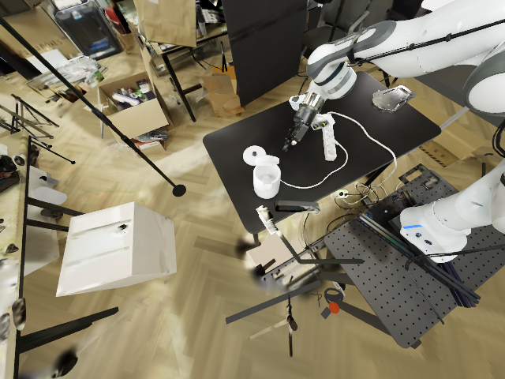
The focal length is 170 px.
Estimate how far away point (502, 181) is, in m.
0.39
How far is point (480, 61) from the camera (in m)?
0.32
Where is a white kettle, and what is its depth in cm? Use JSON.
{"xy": [267, 179], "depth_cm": 90.7}
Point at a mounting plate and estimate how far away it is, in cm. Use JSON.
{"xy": [385, 104], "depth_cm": 108.8}
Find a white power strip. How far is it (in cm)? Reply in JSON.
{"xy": [327, 148], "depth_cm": 95.1}
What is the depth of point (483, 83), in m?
0.28
